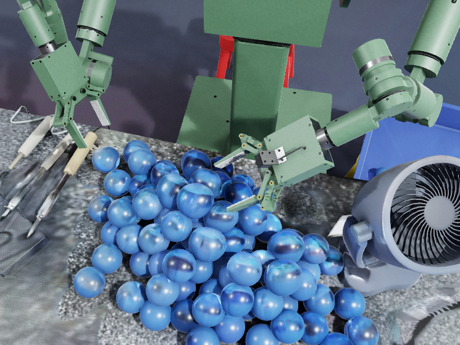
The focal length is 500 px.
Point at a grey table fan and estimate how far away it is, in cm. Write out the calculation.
Location: (386, 220)
Edges: (396, 165), (431, 274)
Apparent size = √((431 - 396)² + (274 - 165)²) = 114 px
True size ≈ 19.4 cm
Distance from the camera = focal length × true size / apparent size = 500 × 19.4 / 114 = 85.1 cm
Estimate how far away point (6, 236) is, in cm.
108.5
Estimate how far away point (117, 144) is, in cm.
124.7
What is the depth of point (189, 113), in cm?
187.3
